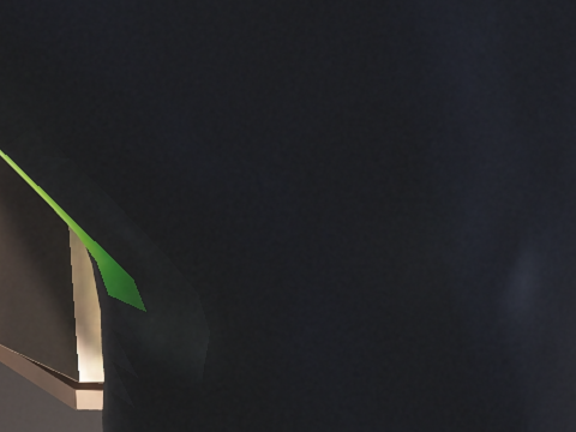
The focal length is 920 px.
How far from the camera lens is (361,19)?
38 millimetres

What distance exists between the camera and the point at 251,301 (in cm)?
4.3

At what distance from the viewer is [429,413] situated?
0.046 meters

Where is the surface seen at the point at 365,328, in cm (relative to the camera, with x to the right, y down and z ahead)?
(0.4, 0.5, 4.3)

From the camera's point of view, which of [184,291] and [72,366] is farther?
[72,366]

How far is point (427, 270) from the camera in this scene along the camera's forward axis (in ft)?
0.137

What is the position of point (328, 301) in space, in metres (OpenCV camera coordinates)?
(0.002, 0.004, 0.042)

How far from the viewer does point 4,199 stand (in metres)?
0.134

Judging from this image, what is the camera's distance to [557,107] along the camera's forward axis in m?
0.044

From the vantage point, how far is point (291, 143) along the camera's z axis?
0.130 feet

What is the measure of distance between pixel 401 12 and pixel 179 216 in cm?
1.4

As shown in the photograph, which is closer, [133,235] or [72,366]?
[133,235]

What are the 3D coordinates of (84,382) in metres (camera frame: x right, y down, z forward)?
(-0.031, 0.025, 0.140)

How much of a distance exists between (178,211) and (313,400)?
0.038 ft

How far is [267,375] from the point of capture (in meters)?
0.045

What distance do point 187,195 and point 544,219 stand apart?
0.70 inches

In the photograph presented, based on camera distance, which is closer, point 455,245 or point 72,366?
point 455,245

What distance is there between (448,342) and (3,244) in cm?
10.6

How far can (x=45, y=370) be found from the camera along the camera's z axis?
0.143 metres

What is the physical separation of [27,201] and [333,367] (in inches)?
3.77

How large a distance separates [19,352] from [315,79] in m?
0.118
